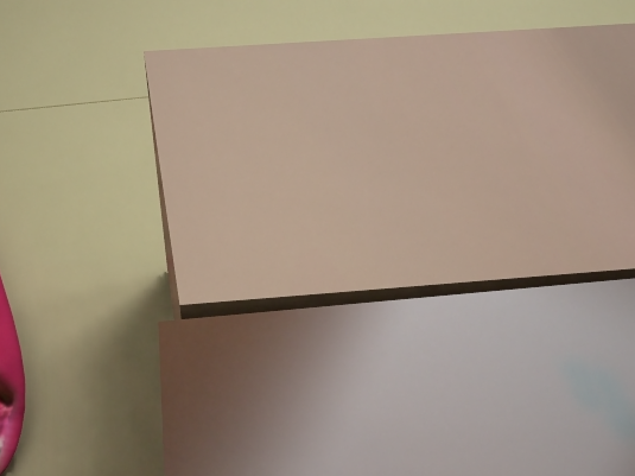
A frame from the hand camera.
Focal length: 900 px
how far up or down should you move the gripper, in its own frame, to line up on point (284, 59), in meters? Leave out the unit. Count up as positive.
-0.085
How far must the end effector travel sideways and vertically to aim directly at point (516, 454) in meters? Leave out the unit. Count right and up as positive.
+0.077, -0.161
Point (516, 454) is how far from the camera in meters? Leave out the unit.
0.330
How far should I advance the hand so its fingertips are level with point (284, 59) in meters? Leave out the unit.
0.406
